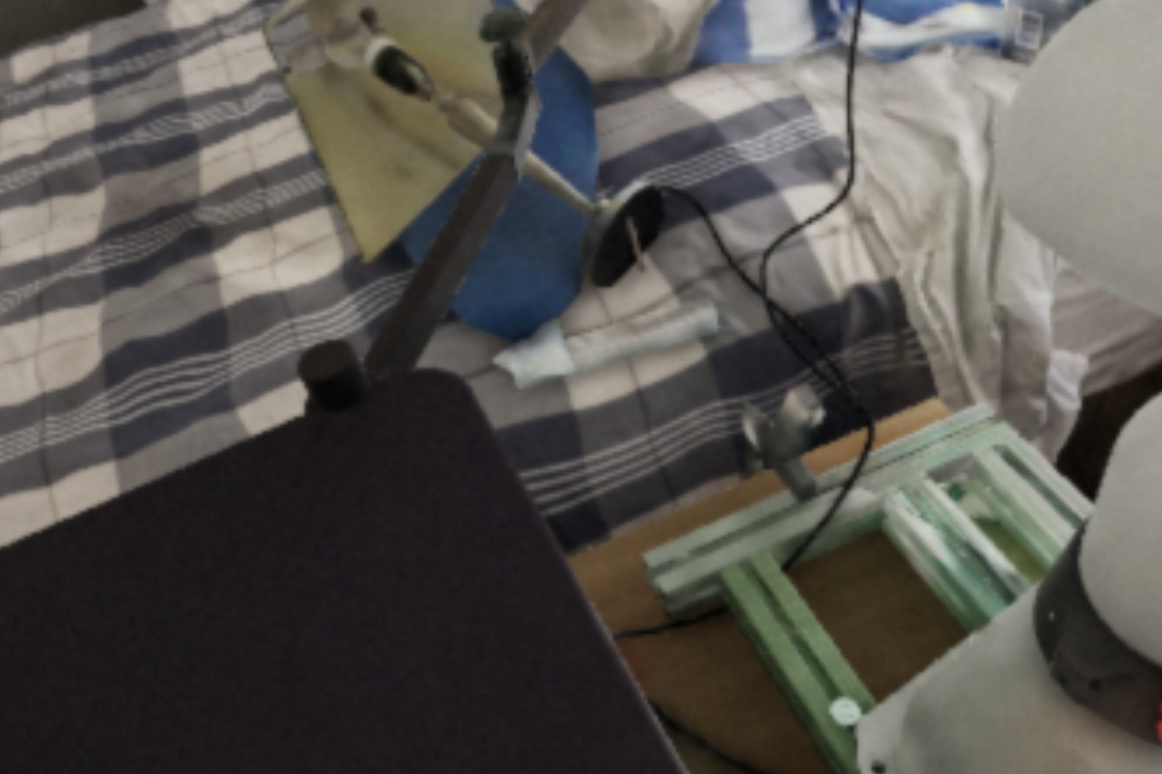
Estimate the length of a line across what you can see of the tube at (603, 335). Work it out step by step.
True size ≈ 22.1 cm
Edge pixels: (501, 364), (713, 305)
Apparent size = √((713 − 501)² + (364 − 305)²) = 220 px
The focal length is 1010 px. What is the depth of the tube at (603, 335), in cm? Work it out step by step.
Distance = focal length × true size / apparent size = 1010 × 22.1 / 220 = 101.5 cm
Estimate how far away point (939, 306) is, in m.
1.01
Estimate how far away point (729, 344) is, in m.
1.03
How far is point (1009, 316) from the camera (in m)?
1.00
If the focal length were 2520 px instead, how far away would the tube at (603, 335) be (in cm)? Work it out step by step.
Distance = focal length × true size / apparent size = 2520 × 22.1 / 220 = 253.1 cm
